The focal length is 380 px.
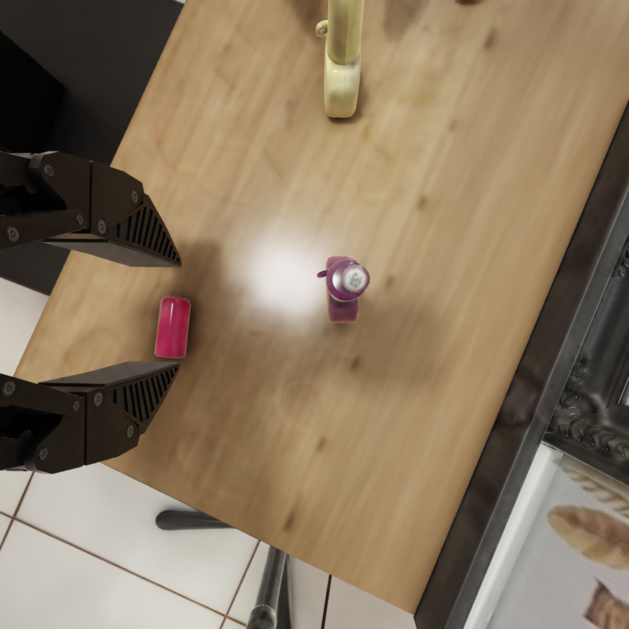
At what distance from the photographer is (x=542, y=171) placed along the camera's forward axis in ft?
0.786

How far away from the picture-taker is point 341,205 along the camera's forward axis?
243mm

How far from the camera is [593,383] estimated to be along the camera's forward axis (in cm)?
20.0

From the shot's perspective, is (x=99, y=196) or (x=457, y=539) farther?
(x=457, y=539)

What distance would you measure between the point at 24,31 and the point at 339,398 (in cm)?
88.7

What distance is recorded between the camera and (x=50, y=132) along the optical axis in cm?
67.5

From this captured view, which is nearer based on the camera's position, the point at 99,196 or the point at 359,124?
the point at 99,196

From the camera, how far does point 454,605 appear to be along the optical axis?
0.203 metres

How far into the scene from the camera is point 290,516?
242mm

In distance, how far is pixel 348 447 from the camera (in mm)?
241

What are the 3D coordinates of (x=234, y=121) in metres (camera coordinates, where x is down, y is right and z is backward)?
(-0.125, -0.052, -0.246)

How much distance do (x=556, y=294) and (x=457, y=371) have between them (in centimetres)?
7.3

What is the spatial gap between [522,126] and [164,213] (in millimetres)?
235

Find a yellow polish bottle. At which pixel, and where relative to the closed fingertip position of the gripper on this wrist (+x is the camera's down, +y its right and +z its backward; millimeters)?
(343, 93), offset (-124, 99, -11)

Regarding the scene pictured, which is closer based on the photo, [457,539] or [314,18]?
[457,539]

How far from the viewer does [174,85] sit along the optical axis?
0.248 m

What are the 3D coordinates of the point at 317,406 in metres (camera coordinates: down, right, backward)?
(0.058, 0.002, -0.242)

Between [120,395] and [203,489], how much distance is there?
128 mm

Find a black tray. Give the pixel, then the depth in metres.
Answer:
(488, 489), 0.215 metres
